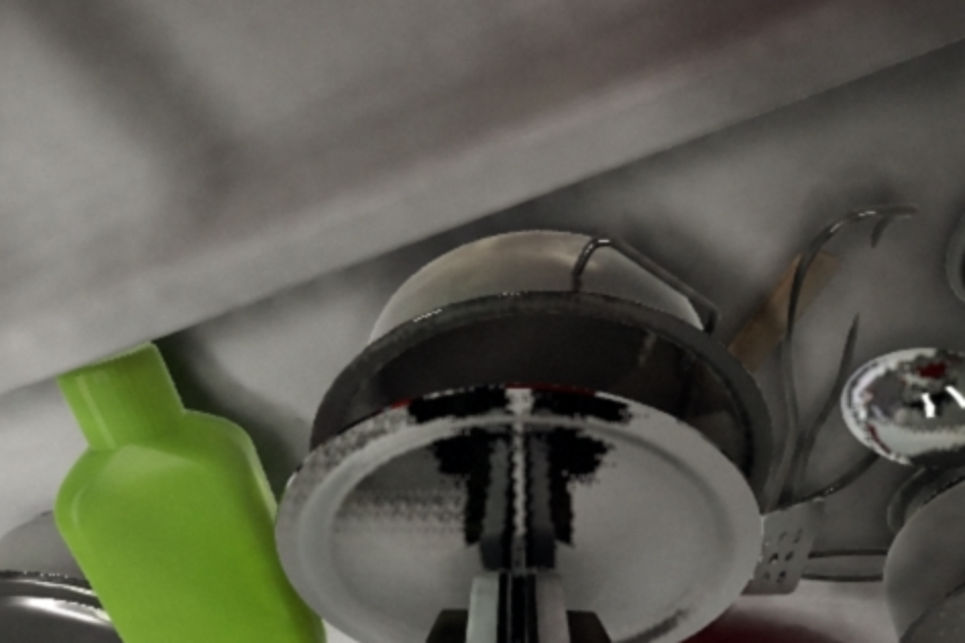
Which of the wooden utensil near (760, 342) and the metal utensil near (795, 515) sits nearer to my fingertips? wooden utensil
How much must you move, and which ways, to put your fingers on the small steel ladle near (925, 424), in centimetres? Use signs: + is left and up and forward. [-10.0, +1.8, +3.7]
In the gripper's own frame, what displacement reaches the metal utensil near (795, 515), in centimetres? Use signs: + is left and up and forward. [-8.7, -2.7, +5.5]
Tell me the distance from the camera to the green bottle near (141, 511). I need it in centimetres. 12.0
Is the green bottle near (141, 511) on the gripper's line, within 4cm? no
